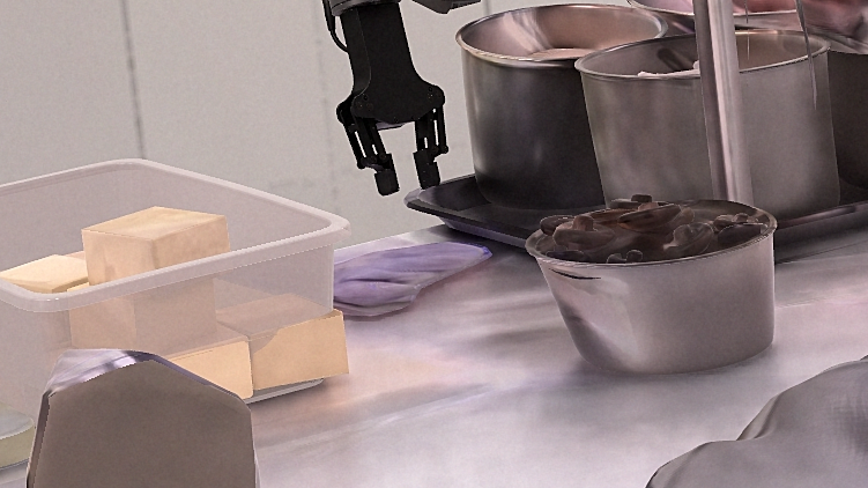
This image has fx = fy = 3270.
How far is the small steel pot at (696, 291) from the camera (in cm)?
226.0
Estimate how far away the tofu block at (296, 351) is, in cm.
235.2
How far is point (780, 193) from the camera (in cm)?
253.8
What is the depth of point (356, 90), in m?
2.58
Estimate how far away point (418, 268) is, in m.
2.56
